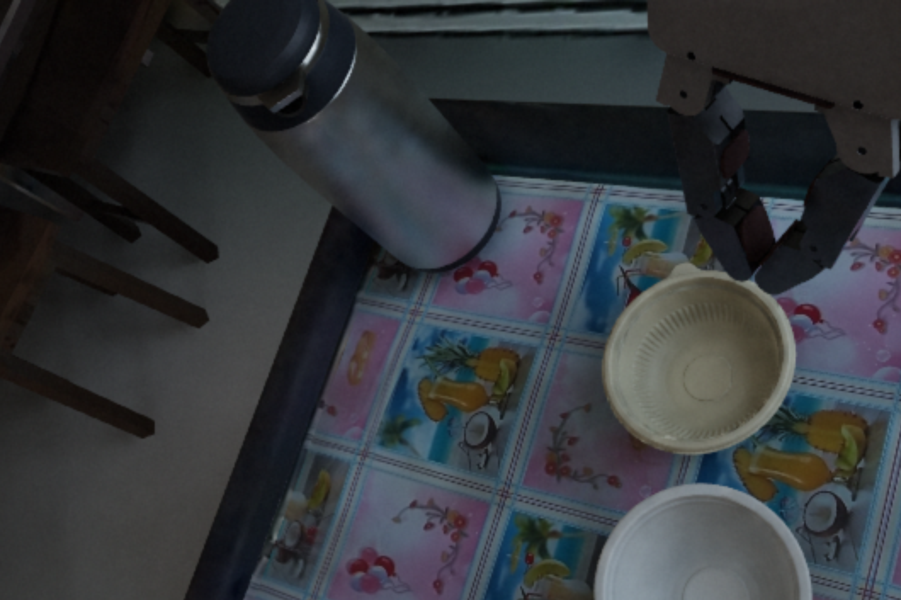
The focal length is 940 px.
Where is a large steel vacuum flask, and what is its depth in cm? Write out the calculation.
Position in the image: (436, 179)
Endpoints: (321, 196), (424, 93)
Span in the image = sqrt((424 - 321)^2 + (196 - 93)^2) = 146 px
True span: about 12.0 cm
Depth = focal length * true span / span in the image = 940 * 12.0 / 146 = 77.3 cm
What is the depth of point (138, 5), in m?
1.78
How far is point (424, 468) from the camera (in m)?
0.85
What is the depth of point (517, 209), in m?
0.90
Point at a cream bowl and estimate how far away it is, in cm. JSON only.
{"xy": [674, 335], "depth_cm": 78.3}
